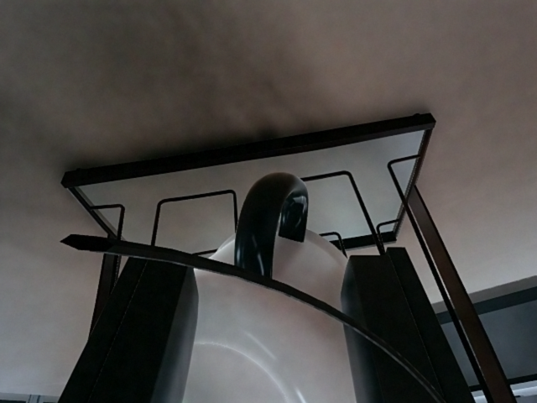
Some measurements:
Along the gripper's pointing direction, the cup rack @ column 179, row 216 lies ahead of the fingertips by 0.127 m.
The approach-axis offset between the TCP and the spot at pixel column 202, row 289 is 0.005 m.
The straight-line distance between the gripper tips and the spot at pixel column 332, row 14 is 0.119 m.
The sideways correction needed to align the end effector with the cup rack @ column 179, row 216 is 0.067 m left.
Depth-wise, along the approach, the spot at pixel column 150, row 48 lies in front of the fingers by 0.098 m.
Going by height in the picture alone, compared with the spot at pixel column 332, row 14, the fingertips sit lower.
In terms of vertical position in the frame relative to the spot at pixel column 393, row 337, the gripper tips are further up.
